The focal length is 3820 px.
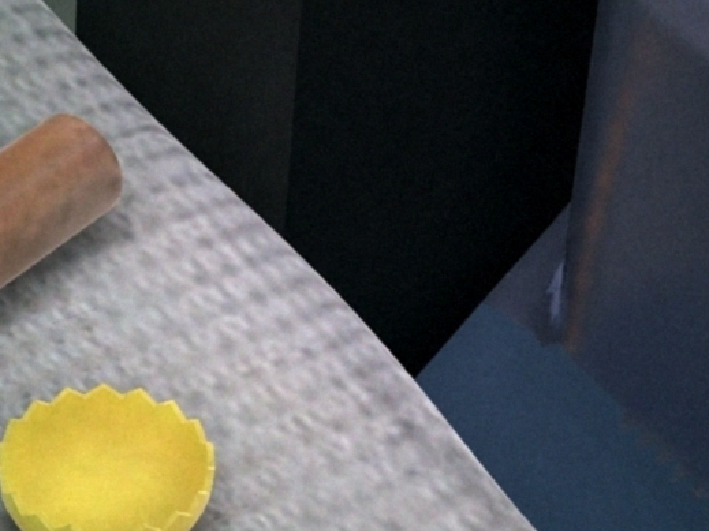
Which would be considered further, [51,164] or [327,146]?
[327,146]

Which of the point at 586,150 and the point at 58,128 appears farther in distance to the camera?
the point at 586,150

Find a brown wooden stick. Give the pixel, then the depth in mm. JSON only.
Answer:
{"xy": [6, 217], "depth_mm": 872}

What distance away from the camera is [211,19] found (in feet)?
3.715

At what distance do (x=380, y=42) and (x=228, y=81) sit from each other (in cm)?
5.7

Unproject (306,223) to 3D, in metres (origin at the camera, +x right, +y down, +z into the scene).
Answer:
(-0.014, -0.013, 1.129)

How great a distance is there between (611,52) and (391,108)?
0.116 m

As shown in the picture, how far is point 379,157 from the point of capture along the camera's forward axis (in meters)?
1.128

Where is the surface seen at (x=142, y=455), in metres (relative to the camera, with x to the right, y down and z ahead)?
(-0.047, 0.042, 0.840)

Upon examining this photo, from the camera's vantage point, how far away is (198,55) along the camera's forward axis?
1148mm

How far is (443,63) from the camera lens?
43.97 inches

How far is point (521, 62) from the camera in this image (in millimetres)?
1133

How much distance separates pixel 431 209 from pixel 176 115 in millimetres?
86

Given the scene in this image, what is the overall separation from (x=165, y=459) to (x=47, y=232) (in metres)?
0.072

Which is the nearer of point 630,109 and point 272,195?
point 630,109

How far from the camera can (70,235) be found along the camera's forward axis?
89.2 cm

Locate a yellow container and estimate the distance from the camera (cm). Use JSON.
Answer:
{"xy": [79, 485], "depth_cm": 83.6}

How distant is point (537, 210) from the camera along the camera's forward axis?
1178 mm

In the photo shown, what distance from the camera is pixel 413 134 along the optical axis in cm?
112.9
